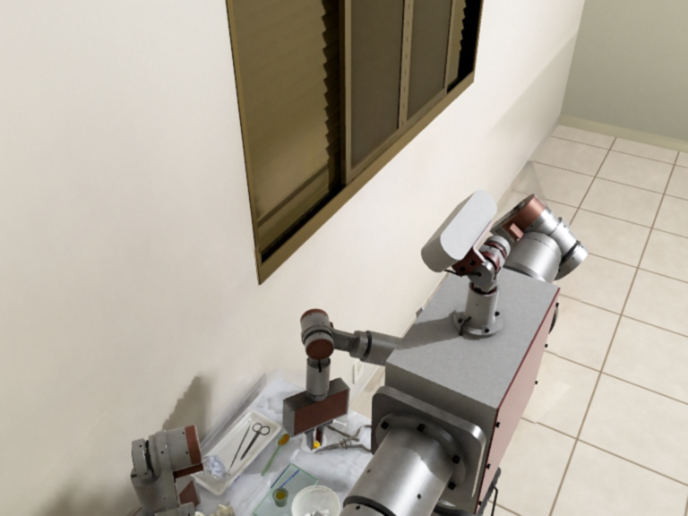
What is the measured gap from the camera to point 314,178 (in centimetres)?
187.4

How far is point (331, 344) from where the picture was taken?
53.34 inches

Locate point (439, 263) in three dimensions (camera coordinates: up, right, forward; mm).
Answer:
(-8, 124, 827)

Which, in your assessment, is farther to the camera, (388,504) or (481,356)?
(481,356)

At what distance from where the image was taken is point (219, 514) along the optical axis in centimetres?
144.2

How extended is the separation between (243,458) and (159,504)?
0.490m

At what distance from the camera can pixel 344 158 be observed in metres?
1.890

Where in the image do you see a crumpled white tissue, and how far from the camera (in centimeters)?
(211,463), 152.7 centimeters

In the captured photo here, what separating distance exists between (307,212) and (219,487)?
0.800m

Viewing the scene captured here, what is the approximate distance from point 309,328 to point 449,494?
0.542m

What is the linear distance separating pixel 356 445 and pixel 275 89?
0.908 meters

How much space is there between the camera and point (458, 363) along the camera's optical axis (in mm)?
888

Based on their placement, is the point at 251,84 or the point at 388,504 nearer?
the point at 388,504

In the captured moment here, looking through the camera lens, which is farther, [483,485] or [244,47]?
[244,47]

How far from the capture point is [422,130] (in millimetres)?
2310

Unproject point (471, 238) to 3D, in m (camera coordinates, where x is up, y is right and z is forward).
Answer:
(0.026, 0.171, 0.849)

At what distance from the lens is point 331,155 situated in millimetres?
1905

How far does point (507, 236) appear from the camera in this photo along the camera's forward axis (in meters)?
1.314
